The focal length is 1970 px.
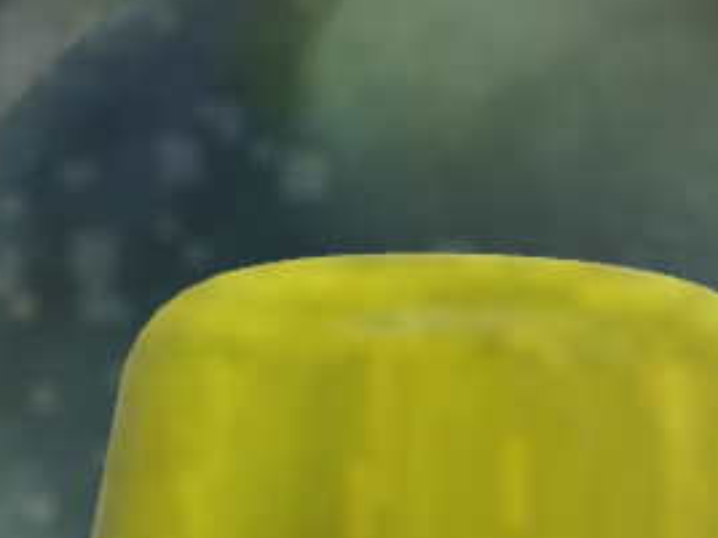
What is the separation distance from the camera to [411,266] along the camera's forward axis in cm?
14.5

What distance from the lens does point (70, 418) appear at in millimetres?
276

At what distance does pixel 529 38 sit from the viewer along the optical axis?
26.5 cm

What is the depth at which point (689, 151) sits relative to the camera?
27.1 cm

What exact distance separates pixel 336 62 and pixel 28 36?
5.1 cm

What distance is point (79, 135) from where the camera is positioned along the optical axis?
0.832 feet

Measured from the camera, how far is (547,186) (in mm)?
284

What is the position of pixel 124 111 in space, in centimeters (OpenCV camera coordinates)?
(-3.0, -2.0, 25.7)

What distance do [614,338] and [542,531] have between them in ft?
0.051

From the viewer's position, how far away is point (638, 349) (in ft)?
0.467

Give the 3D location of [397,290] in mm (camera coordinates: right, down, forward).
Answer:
(3, 2, 143)

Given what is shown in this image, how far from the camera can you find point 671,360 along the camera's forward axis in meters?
0.143

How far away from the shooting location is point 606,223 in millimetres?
284

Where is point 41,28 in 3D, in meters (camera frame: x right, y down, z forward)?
(-0.036, -0.028, 0.230)
